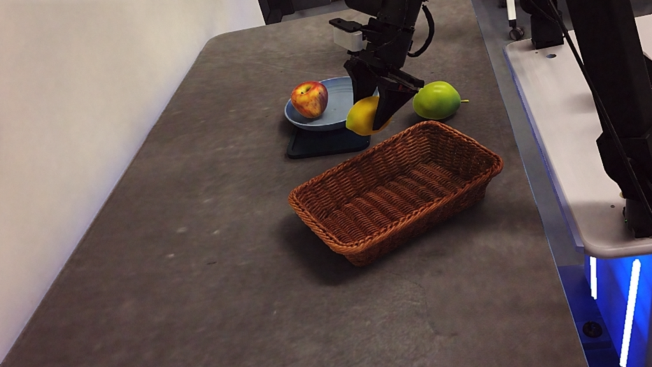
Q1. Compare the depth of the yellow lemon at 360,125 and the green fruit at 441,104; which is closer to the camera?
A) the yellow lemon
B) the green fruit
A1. A

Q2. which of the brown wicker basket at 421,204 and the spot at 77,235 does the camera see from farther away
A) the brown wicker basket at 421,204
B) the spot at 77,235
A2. B

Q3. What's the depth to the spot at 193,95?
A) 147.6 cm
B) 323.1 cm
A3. A

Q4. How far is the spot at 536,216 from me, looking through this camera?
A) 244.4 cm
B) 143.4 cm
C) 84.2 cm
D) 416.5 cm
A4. C

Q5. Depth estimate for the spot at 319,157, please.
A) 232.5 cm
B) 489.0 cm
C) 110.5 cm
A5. C

